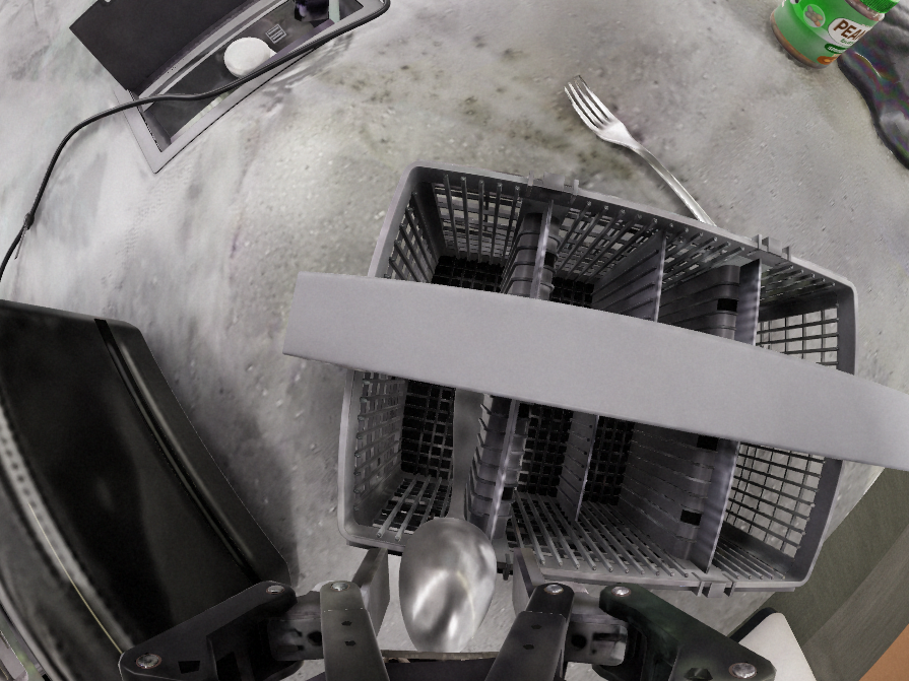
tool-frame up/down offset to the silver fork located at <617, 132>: 24.8cm up
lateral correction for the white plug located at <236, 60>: 18.3cm to the left
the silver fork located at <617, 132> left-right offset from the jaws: 11.1cm to the right
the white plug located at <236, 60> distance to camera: 28.5cm
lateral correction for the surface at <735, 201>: right
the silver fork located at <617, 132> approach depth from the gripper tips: 11.2cm
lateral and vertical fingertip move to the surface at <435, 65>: 1.7cm to the left, 30.4cm up
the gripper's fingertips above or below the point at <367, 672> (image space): above
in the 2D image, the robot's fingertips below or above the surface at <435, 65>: below
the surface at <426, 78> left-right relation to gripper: left
